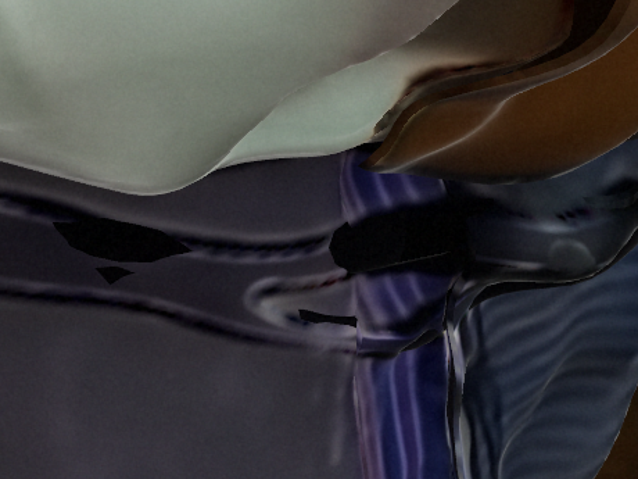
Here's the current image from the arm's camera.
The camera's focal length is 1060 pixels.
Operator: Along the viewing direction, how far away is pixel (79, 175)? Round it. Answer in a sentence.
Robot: The estimated depth of pixel (79, 175) from the camera is 17 centimetres.
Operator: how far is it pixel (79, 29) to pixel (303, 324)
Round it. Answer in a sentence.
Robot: Pixel (303, 324) lies at a distance from pixel (79, 29) of about 12 centimetres.
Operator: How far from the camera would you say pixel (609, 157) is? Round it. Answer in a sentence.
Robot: Measured from the camera, pixel (609, 157) is 27 centimetres away.
